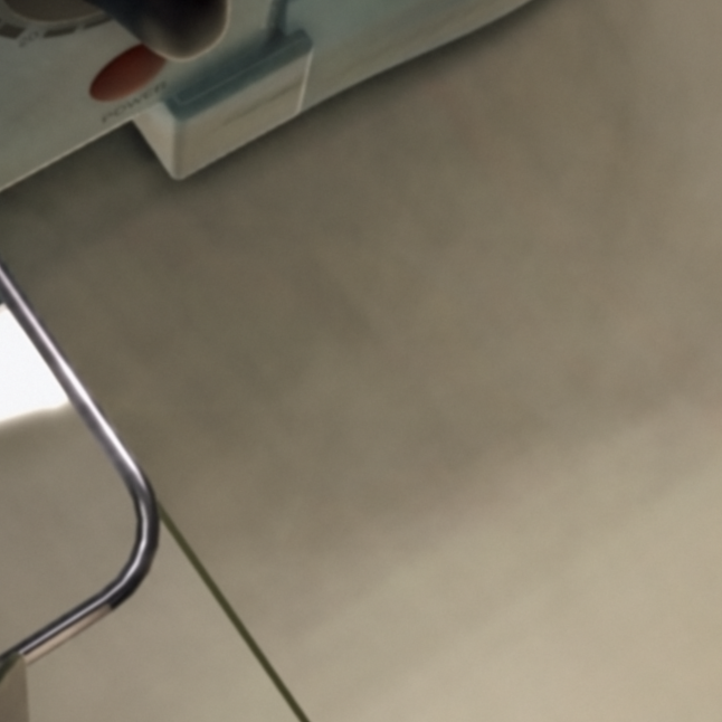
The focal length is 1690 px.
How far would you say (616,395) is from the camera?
0.982 feet

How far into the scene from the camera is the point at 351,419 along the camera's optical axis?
29.2 cm

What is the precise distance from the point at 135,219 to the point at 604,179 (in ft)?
0.279

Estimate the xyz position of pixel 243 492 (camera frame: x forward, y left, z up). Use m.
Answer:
(0.285, 0.020, -0.022)

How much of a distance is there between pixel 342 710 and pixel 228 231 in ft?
0.280

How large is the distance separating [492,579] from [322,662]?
0.032 metres

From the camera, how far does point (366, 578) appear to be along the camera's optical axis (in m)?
0.284

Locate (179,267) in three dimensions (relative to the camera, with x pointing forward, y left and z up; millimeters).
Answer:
(296, 31, 16)

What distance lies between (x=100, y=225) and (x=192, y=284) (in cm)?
1.9

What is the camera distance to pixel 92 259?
295mm

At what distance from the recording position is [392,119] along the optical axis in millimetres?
310

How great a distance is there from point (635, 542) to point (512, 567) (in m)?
0.023

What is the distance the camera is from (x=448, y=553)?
0.940 ft

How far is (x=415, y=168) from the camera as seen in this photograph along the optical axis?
0.308 m

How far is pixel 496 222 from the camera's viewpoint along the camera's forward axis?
307mm

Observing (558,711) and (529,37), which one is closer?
(558,711)

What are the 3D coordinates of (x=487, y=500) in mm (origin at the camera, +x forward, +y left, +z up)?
(290, -22, -24)

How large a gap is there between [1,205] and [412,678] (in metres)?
0.107

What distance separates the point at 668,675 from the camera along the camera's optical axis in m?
0.285
